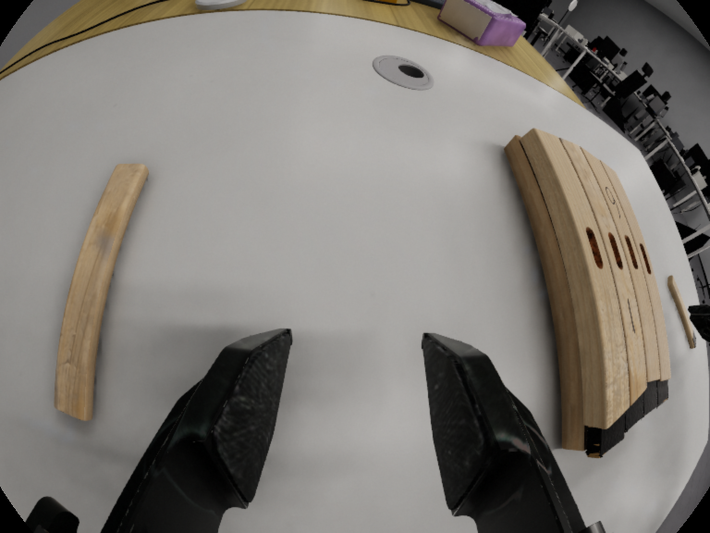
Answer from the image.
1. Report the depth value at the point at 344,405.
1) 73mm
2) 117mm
2
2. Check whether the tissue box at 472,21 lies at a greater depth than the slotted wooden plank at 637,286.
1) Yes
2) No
1
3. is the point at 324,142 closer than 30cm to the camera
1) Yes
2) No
1
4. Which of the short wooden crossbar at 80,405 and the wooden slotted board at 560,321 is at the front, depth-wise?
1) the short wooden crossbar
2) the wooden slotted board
1
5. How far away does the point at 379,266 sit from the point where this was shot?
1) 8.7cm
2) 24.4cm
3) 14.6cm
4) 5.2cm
3
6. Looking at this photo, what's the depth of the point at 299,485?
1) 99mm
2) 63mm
1
